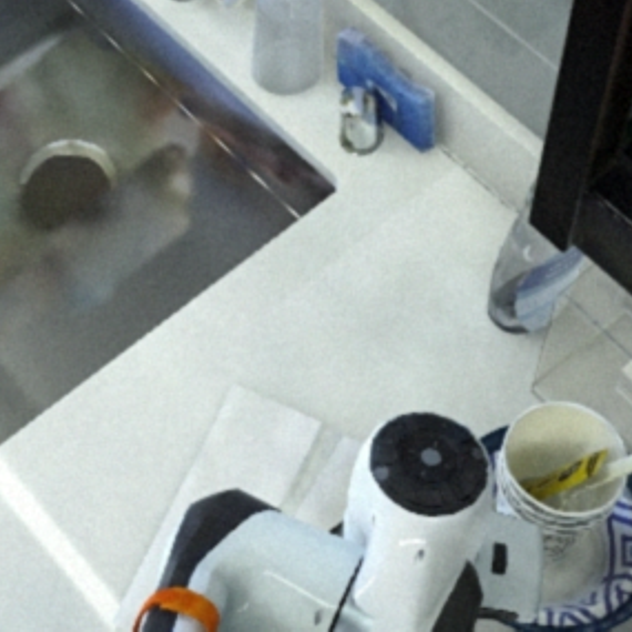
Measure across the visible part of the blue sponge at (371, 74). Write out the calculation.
True size ≈ 12.0 cm
Opposite edges: (337, 44), (434, 129)
Size in pixels = sqrt((434 - 337)^2 + (129 - 44)^2) = 129 px
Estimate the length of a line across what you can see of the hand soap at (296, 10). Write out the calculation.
True size ≈ 5.9 cm
Opposite edges: (255, 13), (321, 9)
Size in pixels = sqrt((321 - 255)^2 + (13 - 9)^2) = 66 px
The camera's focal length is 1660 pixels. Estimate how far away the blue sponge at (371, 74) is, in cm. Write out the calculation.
Depth = focal length * true size / size in pixels = 1660 * 12.0 / 129 = 154.4 cm
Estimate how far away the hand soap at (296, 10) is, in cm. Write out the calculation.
Depth = focal length * true size / size in pixels = 1660 * 5.9 / 66 = 148.4 cm
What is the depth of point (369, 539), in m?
0.955
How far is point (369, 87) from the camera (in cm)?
153.7
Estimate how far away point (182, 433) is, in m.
1.413
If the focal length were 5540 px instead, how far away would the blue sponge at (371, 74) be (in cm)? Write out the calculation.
Depth = focal length * true size / size in pixels = 5540 * 12.0 / 129 = 515.3 cm
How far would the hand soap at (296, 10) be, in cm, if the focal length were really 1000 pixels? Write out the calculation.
Depth = focal length * true size / size in pixels = 1000 * 5.9 / 66 = 89.4 cm
